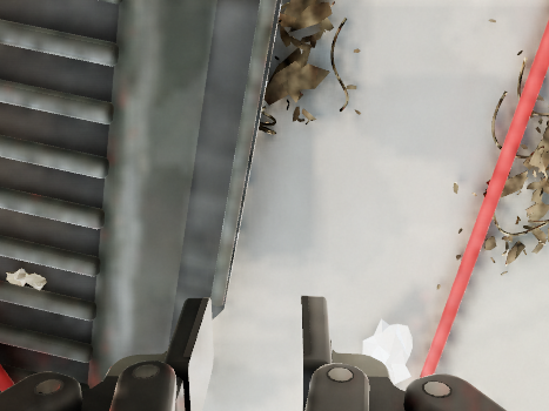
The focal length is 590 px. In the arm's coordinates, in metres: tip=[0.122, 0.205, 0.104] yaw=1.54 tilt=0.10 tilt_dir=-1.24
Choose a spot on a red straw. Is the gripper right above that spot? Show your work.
Red straw: at (462, 273)
Where the gripper would land: (285, 234)
Offset right in the image ≈ 0.069 m
Offset up in the image ≈ -0.011 m
Image right, in the arm's axes = (cos(yaw), sin(yaw)) = (cos(1.54), sin(1.54)) = (0.031, 1.000)
Image up, in the arm's axes = (-sin(yaw), cos(yaw)) = (-1.000, 0.031)
Move = offset right · image right + offset up · image up = 0.069 · (0.031, 1.000) + (-0.011) · (-1.000, 0.031) = (0.013, 0.069) m
Target = tip + move = (0.122, 0.205) + (0.013, 0.069) = (0.135, 0.274) m
Distance to move = √(0.013² + 0.069²) = 0.070 m
Lined up (within 0.02 m)? 0.070 ≥ 0.02, so no
